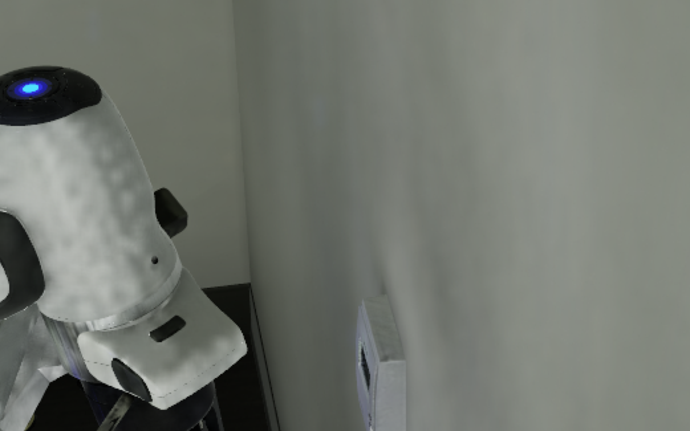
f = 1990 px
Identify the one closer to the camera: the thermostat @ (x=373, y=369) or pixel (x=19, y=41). the thermostat @ (x=373, y=369)
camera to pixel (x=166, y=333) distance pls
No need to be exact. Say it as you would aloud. one hundred twelve centimetres
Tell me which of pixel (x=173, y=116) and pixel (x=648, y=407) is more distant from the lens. pixel (x=173, y=116)
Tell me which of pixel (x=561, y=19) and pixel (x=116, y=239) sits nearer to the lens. pixel (x=561, y=19)
